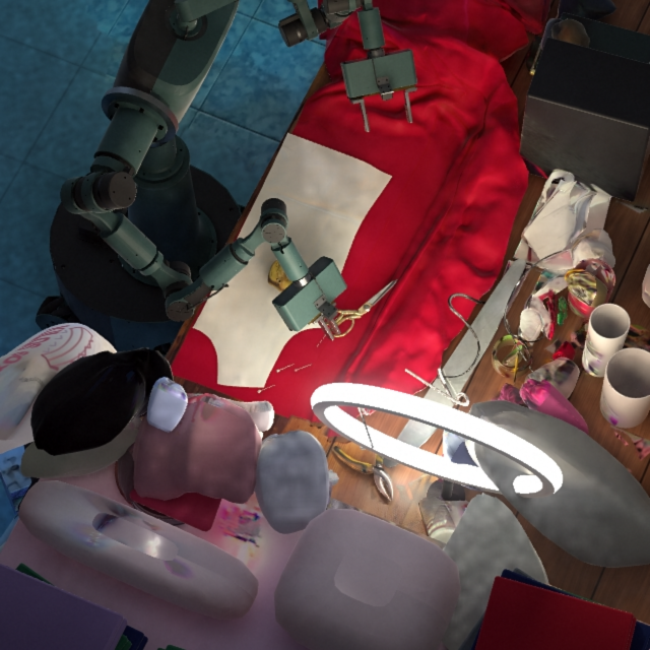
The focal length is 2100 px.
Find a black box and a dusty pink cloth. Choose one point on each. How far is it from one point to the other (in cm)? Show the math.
Black box: at (611, 118), depth: about 438.2 cm
Dusty pink cloth: at (222, 437), depth: about 402.6 cm
Gap across the image: about 102.6 cm
Depth gap = 438.2 - 402.6 = 35.6 cm
Straight-line distance = sqrt(gap across the image^2 + depth gap^2) = sqrt(102.6^2 + 35.6^2) = 108.6 cm
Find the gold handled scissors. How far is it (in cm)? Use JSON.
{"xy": [358, 314], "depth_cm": 445.6}
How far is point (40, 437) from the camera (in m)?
3.968
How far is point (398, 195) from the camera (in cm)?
464.4
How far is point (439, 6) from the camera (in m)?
4.781
